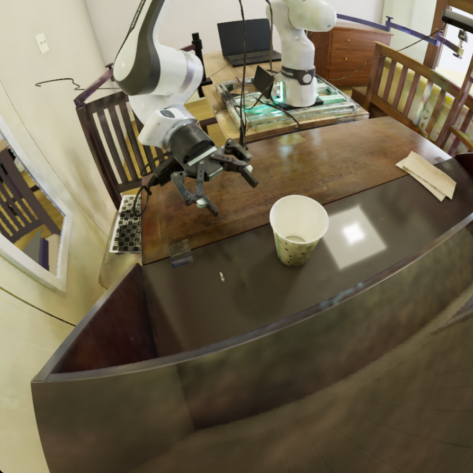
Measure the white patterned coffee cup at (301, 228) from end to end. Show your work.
Actual size ≈ 10.7 cm
Endpoints: (293, 194), (308, 257)
Size in the image = √((308 − 293)² + (257 − 194)²) = 65 px
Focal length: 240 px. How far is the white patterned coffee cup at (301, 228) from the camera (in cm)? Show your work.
Distance = focal length × actual size ÷ size in the image = 240 × 10.7 ÷ 65 = 39.5 cm
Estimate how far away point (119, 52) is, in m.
0.296
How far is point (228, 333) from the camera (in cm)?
35.9
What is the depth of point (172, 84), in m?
0.365
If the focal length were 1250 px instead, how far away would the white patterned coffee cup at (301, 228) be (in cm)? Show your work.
Distance = focal length × actual size ÷ size in the image = 1250 × 10.7 ÷ 65 = 205.8 cm
